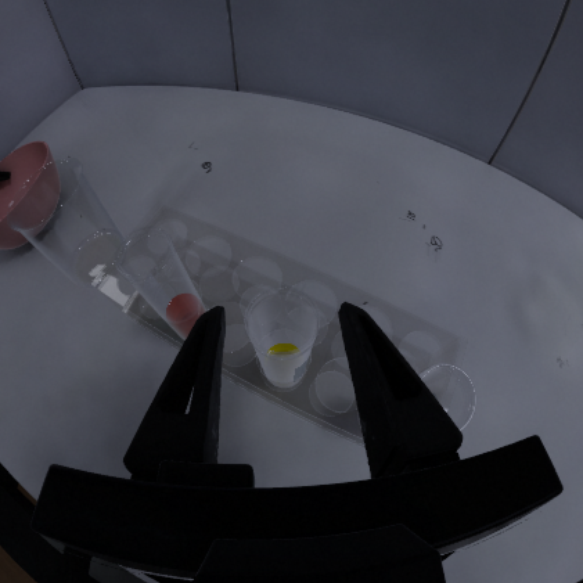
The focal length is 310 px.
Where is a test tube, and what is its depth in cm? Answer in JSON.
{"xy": [297, 315], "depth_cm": 14.9}
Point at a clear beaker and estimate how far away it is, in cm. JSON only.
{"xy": [51, 216], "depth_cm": 17.9}
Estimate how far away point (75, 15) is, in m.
0.327
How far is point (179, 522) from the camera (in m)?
0.038
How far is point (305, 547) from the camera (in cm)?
3.1
